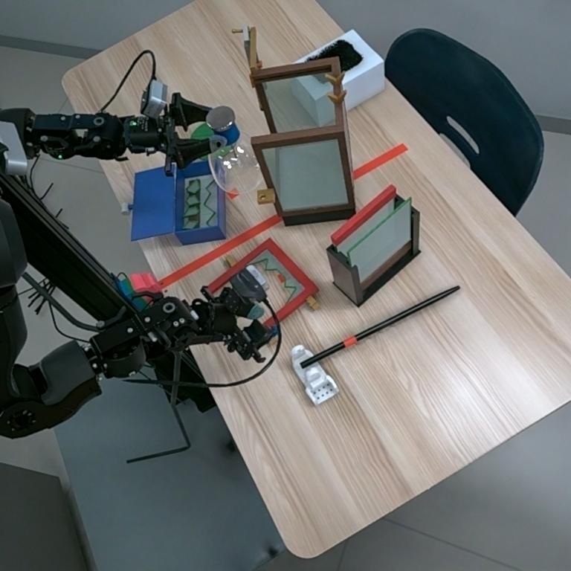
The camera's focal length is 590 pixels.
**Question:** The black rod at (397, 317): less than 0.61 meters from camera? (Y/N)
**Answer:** N.

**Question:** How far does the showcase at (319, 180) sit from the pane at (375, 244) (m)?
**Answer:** Roughly 0.150 meters.

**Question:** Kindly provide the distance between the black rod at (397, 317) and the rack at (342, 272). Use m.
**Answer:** Roughly 0.123 meters.

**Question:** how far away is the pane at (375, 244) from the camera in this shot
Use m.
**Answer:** Roughly 0.907 meters.

